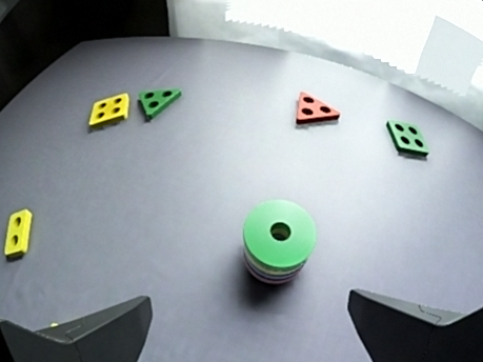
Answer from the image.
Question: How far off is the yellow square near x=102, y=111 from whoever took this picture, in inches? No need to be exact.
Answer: 10 inches

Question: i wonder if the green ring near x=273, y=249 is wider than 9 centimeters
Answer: no

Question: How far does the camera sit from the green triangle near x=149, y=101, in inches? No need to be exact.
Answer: 10 inches

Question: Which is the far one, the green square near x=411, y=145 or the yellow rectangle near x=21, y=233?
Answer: the green square

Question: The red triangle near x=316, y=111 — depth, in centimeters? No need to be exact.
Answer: 24 centimeters

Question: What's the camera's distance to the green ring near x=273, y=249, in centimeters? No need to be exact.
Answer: 15 centimeters

